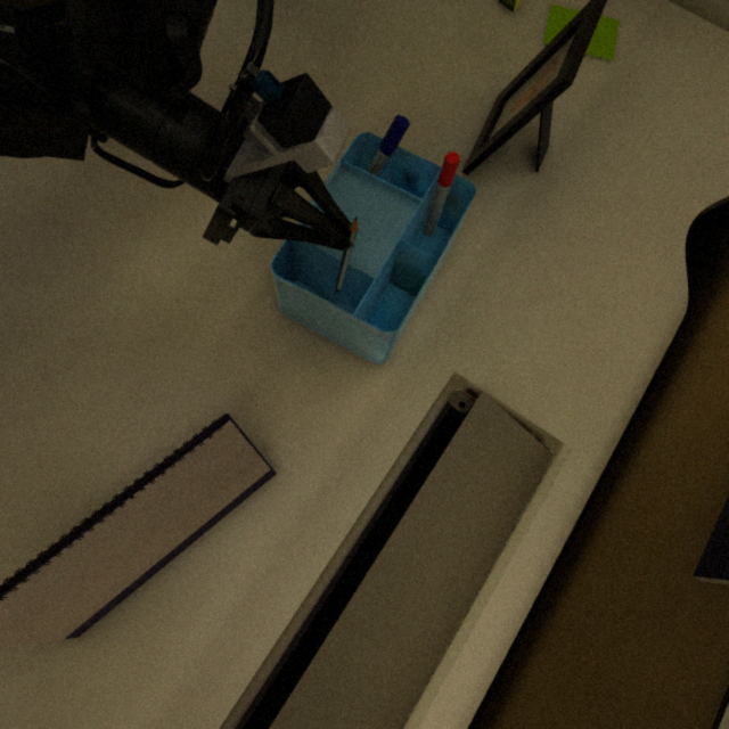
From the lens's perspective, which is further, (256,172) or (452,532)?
(452,532)

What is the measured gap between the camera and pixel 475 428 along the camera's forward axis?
0.557 meters

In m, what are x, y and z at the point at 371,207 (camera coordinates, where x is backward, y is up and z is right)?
(-0.567, 0.163, 0.008)

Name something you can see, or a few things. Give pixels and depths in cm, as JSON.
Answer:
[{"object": "red-capped marker", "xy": [439, 189], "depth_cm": 57.6}, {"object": "desk calendar", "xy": [85, 555], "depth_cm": 39.1}, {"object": "grey cable tray cover", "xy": [398, 609], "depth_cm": 51.2}]

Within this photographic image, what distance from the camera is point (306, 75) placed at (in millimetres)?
314

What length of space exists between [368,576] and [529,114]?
19.49 inches

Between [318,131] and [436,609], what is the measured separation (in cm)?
43.8

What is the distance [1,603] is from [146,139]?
321mm

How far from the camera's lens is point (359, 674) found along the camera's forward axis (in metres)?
0.494

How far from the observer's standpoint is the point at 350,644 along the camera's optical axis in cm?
49.2

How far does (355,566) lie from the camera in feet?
2.134

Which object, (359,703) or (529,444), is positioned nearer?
(359,703)

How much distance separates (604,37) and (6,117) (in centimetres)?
79.0

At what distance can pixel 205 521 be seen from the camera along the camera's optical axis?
51.5cm

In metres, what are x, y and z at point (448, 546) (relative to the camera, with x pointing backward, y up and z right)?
(-0.536, -0.179, 0.082)

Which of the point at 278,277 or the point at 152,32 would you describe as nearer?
the point at 152,32

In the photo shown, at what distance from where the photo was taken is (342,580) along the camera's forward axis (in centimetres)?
64.5

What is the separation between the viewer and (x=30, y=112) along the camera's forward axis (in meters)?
0.318
